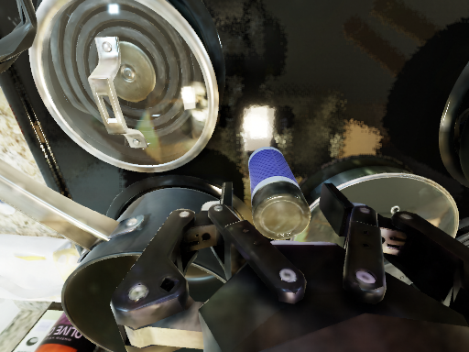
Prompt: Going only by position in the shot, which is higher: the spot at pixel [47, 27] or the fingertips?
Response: the spot at pixel [47, 27]

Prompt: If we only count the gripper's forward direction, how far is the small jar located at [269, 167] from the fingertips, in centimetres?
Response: 3 centimetres

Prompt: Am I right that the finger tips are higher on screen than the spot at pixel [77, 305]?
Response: yep

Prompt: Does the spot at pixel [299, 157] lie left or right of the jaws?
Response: right

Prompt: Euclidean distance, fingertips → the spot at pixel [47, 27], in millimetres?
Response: 236 millimetres

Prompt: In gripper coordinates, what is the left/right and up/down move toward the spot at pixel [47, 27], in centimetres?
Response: left by 19 centimetres, up by 13 centimetres

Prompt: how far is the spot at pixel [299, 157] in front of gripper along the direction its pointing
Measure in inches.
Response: 4 inches

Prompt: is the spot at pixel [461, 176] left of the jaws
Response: nope

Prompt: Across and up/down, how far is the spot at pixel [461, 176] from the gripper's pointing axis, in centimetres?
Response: right by 24 centimetres, down by 2 centimetres

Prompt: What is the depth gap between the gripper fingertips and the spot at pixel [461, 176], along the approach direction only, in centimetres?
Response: 9 centimetres

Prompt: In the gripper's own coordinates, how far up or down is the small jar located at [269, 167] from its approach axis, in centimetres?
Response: up by 1 centimetre

